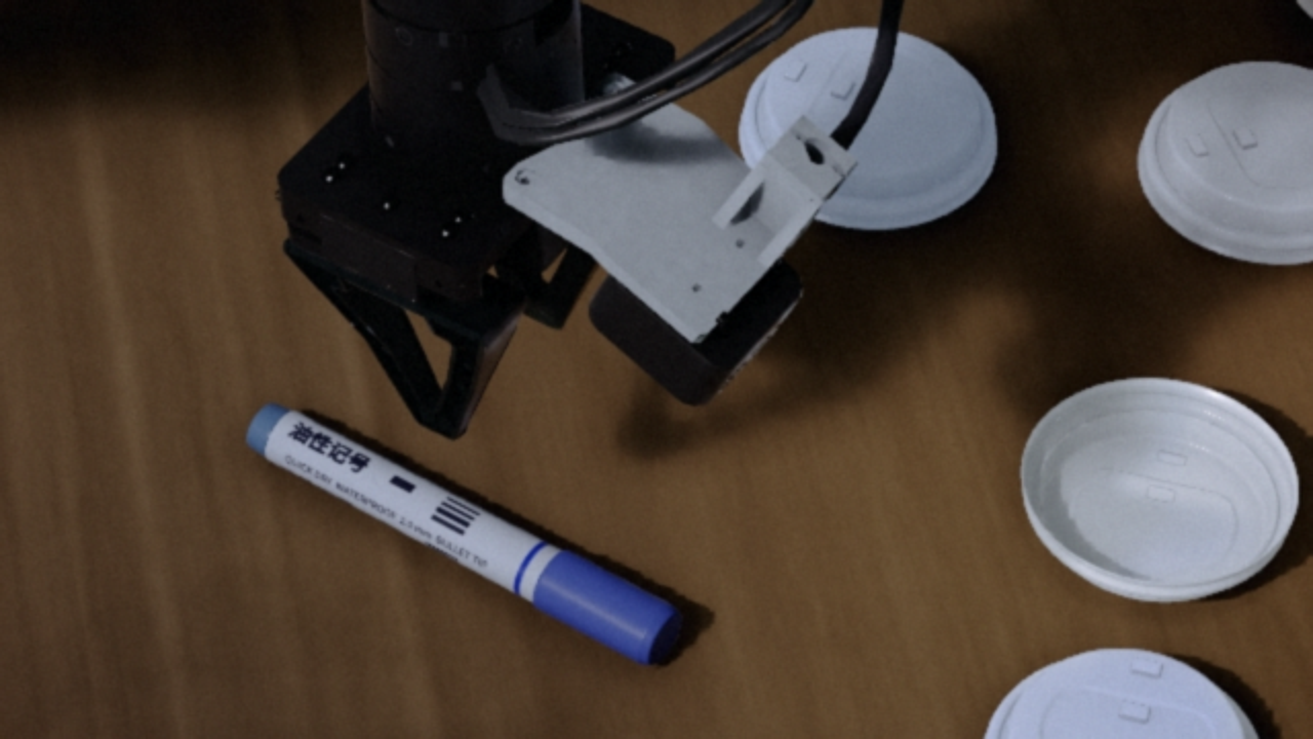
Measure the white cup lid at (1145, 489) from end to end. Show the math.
Real span ≈ 8.2 cm
Edges: (1021, 489), (1298, 489)
Apparent span = 1298 − 1021 = 277 px
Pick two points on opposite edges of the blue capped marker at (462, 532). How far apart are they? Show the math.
Real span ≈ 1.8 cm
Edges: (449, 558), (477, 505)
Apparent span = √((477 − 449)² + (558 − 505)²) = 60 px
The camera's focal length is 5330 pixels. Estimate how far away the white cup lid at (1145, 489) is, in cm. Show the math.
Distance = focal length × real span / apparent span = 5330 × 8.2 / 277 = 157.8 cm
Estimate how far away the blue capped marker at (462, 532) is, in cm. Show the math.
Distance = focal length × real span / apparent span = 5330 × 1.8 / 60 = 159.9 cm
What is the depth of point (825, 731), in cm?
152.1
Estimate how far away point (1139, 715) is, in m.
1.504
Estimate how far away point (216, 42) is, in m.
1.709
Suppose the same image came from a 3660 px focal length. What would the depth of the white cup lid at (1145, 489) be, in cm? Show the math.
Distance = focal length × real span / apparent span = 3660 × 8.2 / 277 = 108.3 cm
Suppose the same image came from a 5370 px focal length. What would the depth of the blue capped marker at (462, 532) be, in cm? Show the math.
Distance = focal length × real span / apparent span = 5370 × 1.8 / 60 = 161.1 cm
